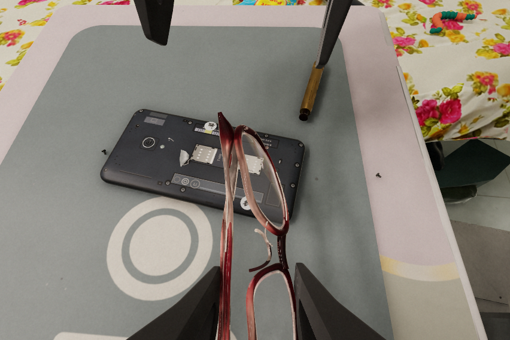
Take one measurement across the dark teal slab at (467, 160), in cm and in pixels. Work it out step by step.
True size ≈ 13.5 cm
Edge pixels: (458, 147), (483, 184)
Size in pixels = √((483 − 458)² + (184 − 147)²) = 45 px
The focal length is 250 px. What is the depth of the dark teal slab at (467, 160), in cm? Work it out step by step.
Depth = focal length × true size / size in pixels = 250 × 13.5 / 45 = 75.0 cm
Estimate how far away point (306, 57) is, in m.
0.262
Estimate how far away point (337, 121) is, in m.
0.225
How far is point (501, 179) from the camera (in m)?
0.872
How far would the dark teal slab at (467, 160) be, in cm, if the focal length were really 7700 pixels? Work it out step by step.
Depth = focal length × true size / size in pixels = 7700 × 13.5 / 45 = 2310.0 cm
